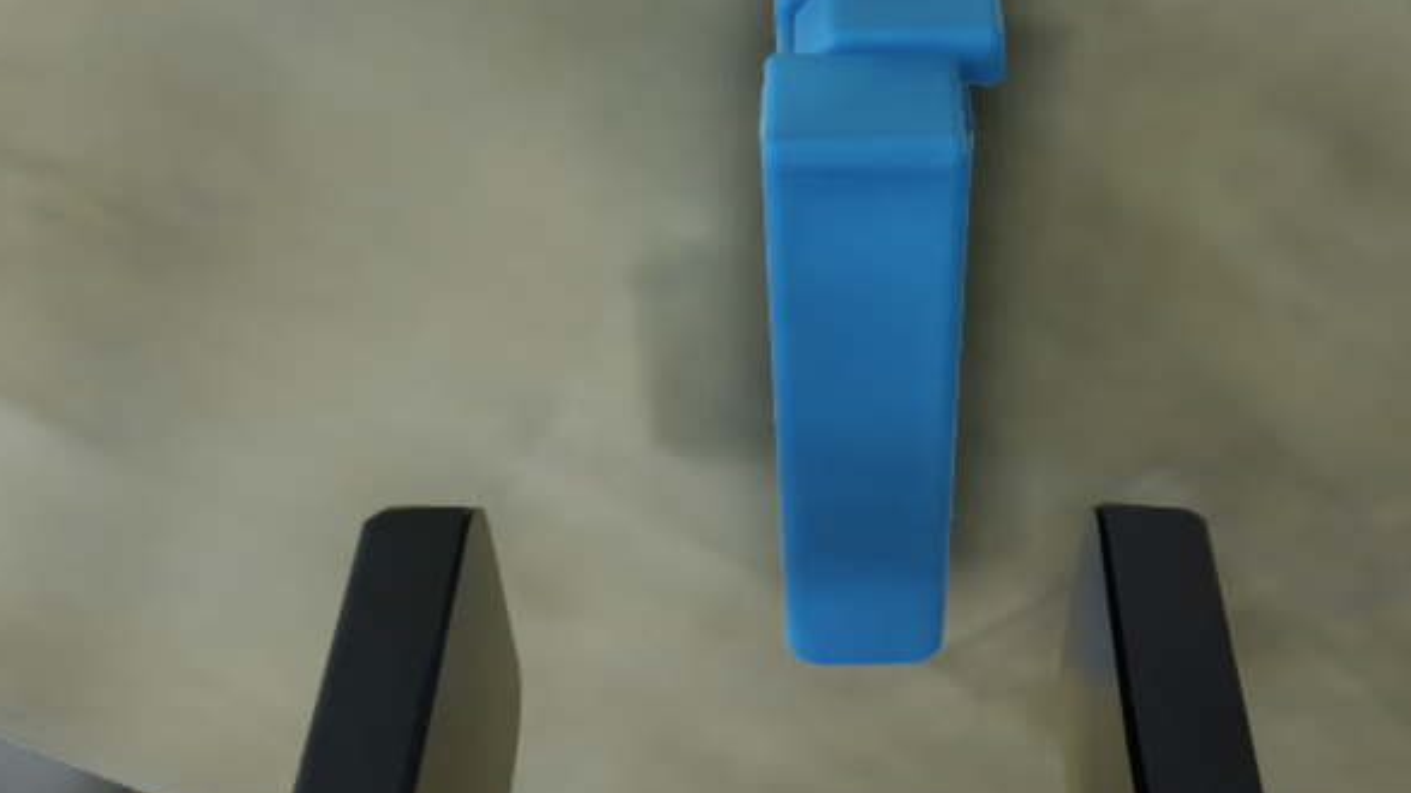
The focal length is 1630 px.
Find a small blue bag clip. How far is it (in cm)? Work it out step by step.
Location: (861, 376)
Opposite edges: (769, 300), (961, 312)
Size in the image = √((961 − 769)² + (312 − 300)²) = 192 px
True size ≈ 1.2 cm
Distance = focal length × true size ÷ size in the image = 1630 × 1.2 ÷ 192 = 10.2 cm
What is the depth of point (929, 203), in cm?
9.2
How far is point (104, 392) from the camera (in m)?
0.118
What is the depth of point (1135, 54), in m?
0.098
